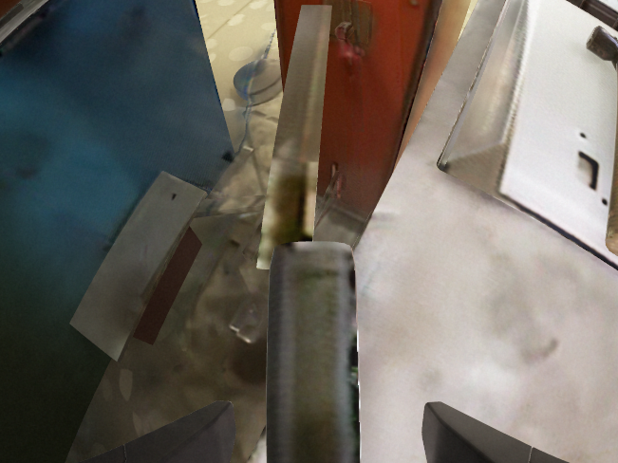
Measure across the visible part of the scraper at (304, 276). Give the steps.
Physical span ≈ 3.1 cm
Endpoints: (268, 278), (355, 274)
Span in the image = sqrt((355 - 268)^2 + (278 - 274)^2) = 87 px
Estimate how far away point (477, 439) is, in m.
0.06
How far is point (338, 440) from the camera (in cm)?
11.1
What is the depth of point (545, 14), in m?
0.21
